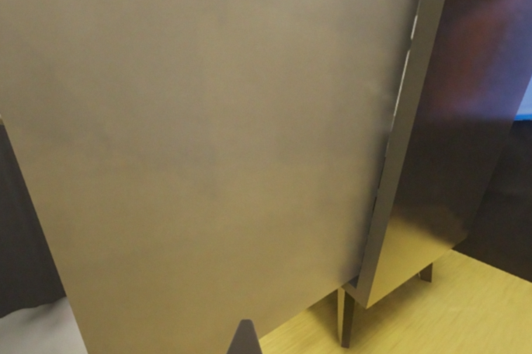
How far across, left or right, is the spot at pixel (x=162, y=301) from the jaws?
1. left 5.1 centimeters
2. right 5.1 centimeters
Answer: 1
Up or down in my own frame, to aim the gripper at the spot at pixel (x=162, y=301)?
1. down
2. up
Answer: 1
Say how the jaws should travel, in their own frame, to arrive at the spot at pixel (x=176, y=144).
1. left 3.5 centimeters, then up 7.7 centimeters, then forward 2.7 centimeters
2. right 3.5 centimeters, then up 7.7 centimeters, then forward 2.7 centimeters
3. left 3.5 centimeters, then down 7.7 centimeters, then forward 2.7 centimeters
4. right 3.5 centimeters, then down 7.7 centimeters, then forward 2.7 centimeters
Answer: 1
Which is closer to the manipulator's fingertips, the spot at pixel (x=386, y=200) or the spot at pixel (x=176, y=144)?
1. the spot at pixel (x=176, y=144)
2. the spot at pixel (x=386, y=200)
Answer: 1
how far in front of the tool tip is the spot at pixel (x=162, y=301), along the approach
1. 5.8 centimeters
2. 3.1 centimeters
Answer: 2
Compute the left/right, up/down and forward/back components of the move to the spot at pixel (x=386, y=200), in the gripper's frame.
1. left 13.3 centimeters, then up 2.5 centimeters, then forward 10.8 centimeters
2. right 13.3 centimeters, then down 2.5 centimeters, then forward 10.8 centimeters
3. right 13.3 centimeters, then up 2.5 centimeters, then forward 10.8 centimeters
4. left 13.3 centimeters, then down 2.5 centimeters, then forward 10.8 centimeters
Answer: 3
